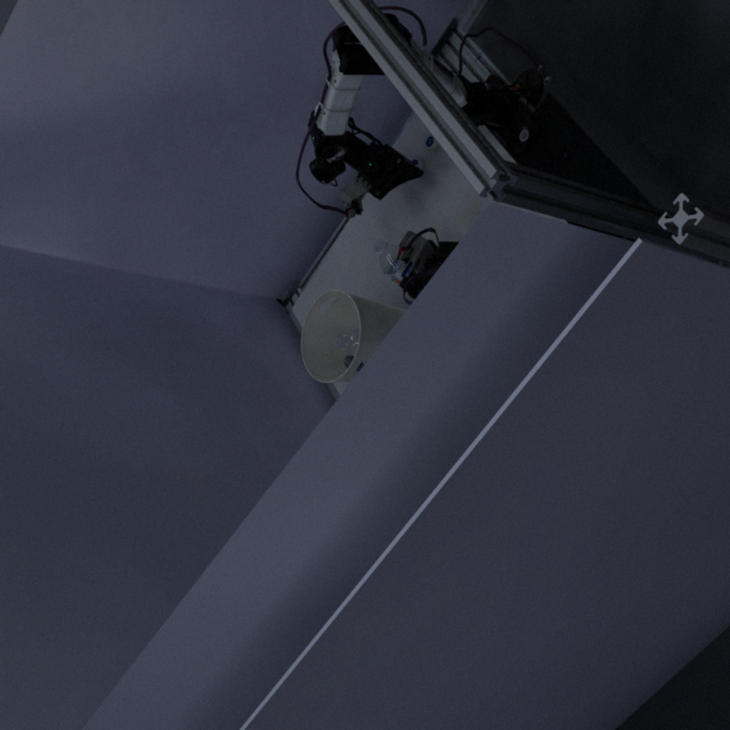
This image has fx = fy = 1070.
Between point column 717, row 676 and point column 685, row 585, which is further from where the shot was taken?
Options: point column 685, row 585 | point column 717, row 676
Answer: point column 717, row 676
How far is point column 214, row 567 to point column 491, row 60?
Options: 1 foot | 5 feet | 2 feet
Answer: 5 feet
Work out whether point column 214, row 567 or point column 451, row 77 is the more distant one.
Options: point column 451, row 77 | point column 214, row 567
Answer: point column 451, row 77
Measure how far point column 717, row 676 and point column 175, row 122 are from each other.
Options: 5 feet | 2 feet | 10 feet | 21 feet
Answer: 5 feet
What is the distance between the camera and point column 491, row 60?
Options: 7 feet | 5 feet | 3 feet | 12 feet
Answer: 7 feet
